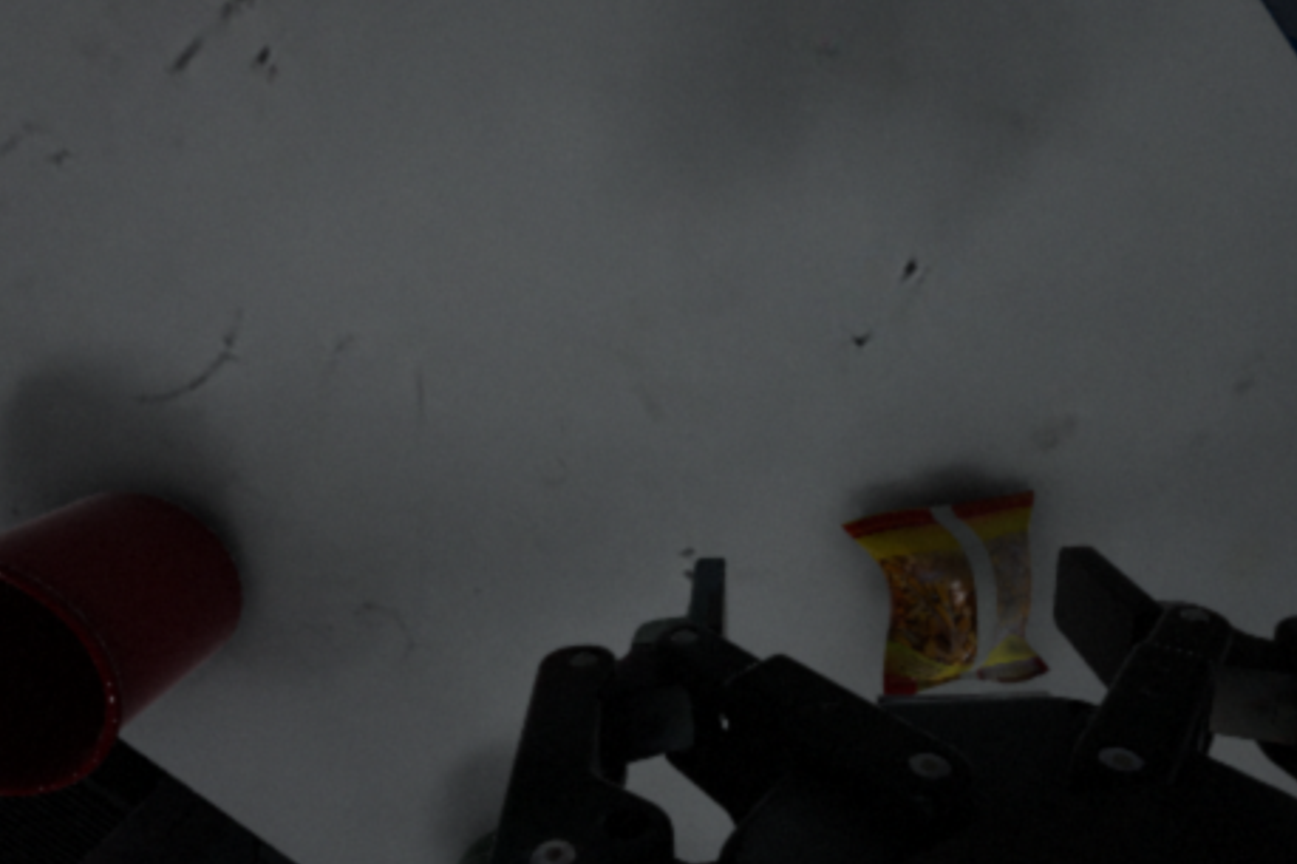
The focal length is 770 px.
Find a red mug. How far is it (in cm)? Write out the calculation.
Pixel: (148, 584)
Edges: (8, 530), (86, 775)
Size in the image = √((86 - 8)² + (775 - 530)²) = 257 px
Real size ≈ 9.7 cm
Depth = focal length · real size / size in the image = 770 · 9.7 / 257 = 29.1 cm
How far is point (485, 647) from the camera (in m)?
0.37
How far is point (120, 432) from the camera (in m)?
0.34
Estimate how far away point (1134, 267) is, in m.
0.32
